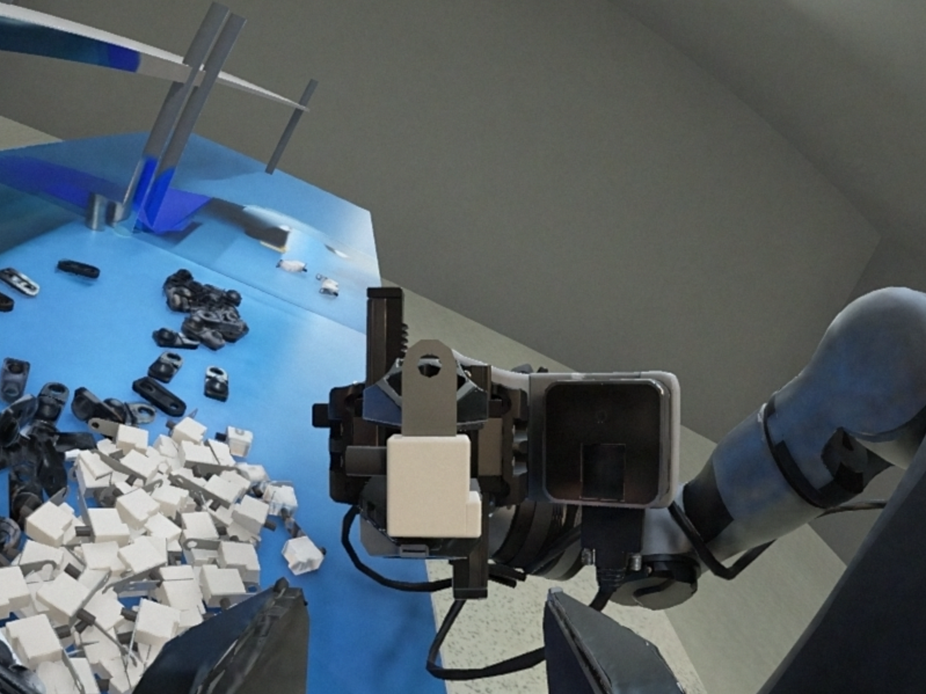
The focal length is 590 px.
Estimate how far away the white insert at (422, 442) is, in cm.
10.6
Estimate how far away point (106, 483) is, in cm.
27.6
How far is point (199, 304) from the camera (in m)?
0.541
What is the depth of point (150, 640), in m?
0.208
